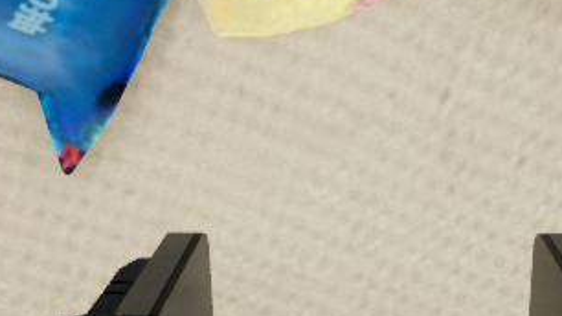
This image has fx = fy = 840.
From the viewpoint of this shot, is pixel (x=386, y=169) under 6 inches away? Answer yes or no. No.
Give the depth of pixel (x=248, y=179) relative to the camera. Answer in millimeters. About 339 millimeters.
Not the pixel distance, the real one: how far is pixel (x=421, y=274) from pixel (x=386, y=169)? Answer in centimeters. About 5.3 centimeters.
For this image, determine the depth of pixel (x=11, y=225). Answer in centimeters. About 35.3 centimeters.
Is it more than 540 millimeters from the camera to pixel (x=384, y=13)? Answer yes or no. No.
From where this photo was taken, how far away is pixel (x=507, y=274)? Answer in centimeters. About 35.3 centimeters.
